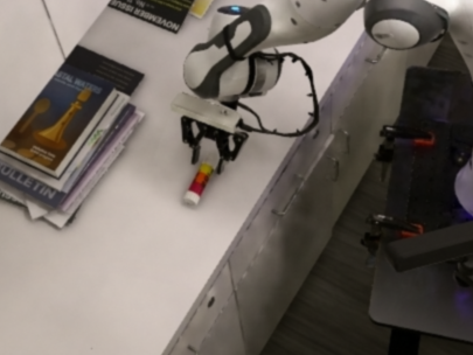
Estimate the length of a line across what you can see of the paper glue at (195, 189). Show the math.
True span ≈ 9.0 cm
Opposite edges: (188, 204), (208, 165)
Apparent span = √((208 - 188)² + (204 - 165)²) = 44 px
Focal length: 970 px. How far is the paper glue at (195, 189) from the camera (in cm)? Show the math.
Depth = focal length · true span / apparent span = 970 · 9.0 / 44 = 198.4 cm
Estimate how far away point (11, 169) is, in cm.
204.5
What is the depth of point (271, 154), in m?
2.004
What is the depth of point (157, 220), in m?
1.965
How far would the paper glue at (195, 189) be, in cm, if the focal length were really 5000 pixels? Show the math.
Depth = focal length · true span / apparent span = 5000 · 9.0 / 44 = 1022.7 cm
